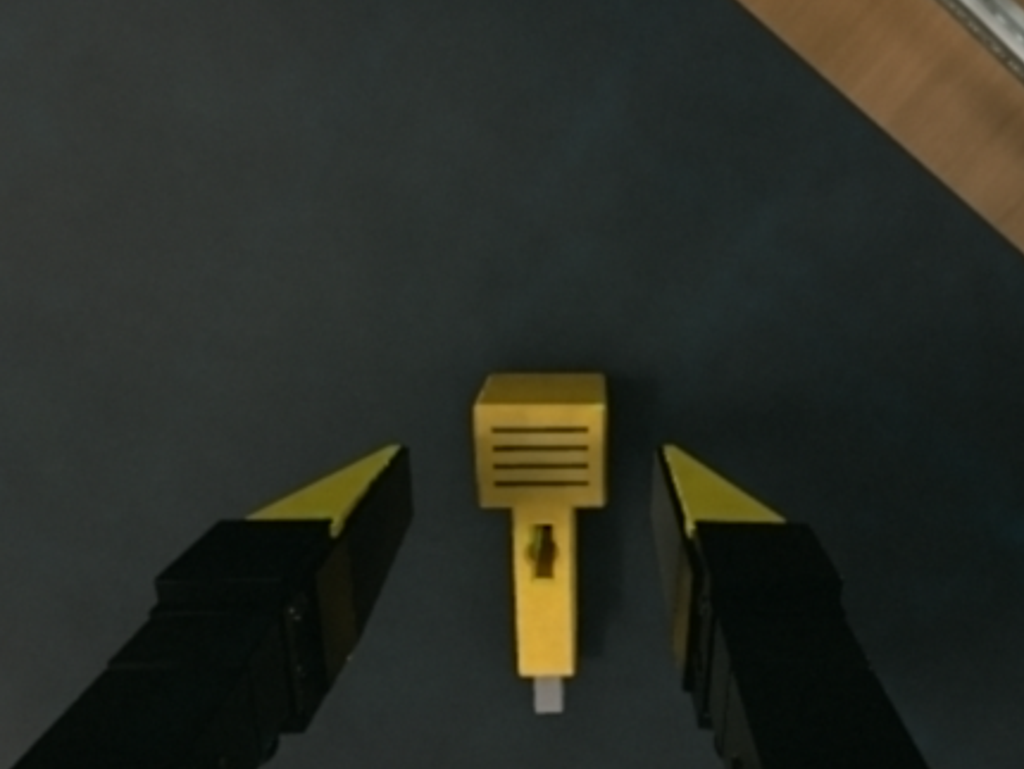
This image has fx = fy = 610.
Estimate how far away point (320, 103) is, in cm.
14.1
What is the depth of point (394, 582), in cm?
17.3
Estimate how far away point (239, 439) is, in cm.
16.2
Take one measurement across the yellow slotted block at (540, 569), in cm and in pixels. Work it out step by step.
Physical size ≈ 9.0 cm
Edge pixels: (540, 374), (540, 711)
Apparent size = 711 - 374 = 337 px
